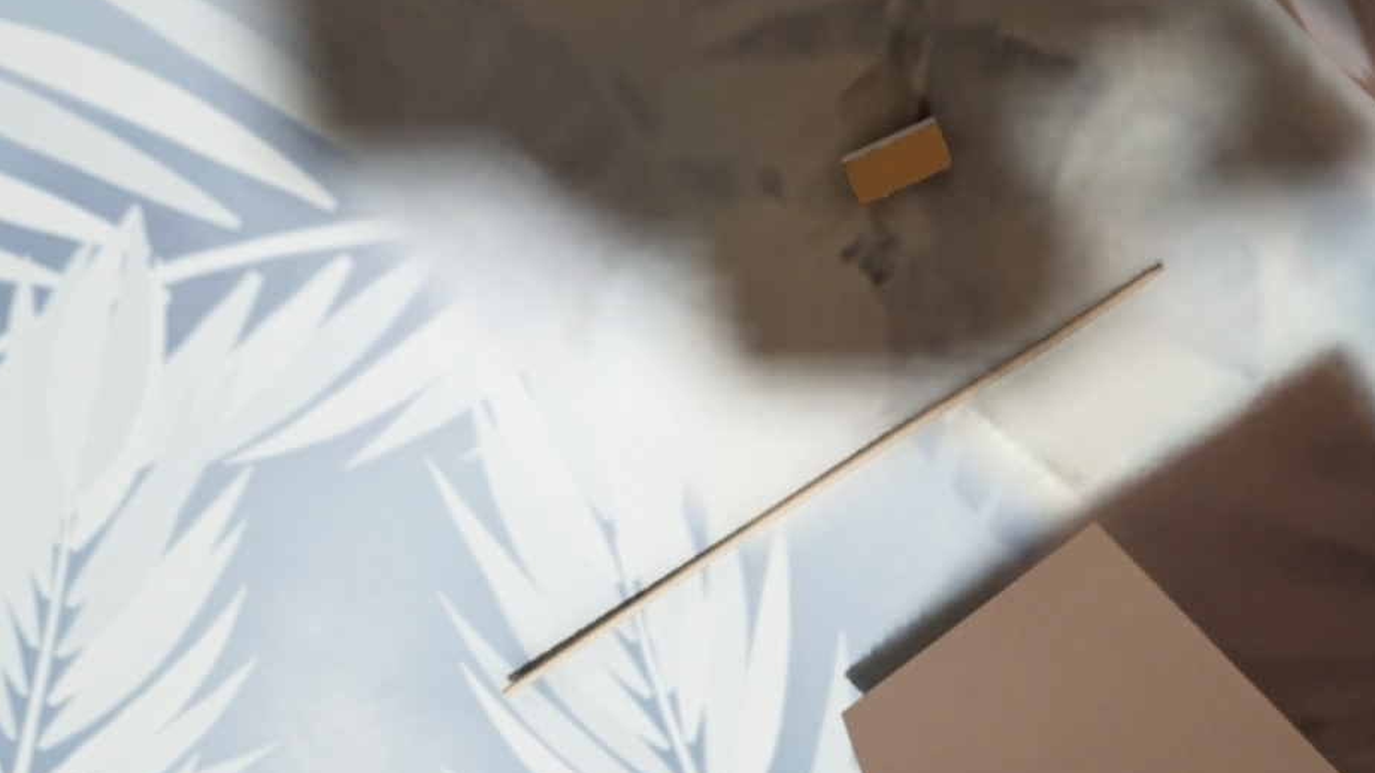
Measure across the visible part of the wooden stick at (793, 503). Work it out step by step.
True size ≈ 19.6 cm
Edge pixels: (501, 692), (1162, 266)
Size in pixels = √((1162 - 501)² + (692 - 266)²) = 786 px
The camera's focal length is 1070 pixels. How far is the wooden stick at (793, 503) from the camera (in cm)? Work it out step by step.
Distance from the camera = focal length × true size / size in pixels = 1070 × 19.6 / 786 = 26.7 cm
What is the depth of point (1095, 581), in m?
0.252
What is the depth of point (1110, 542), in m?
0.258
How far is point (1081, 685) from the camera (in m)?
0.233
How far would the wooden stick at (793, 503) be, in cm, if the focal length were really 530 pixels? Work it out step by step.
Distance from the camera = focal length × true size / size in pixels = 530 × 19.6 / 786 = 13.2 cm
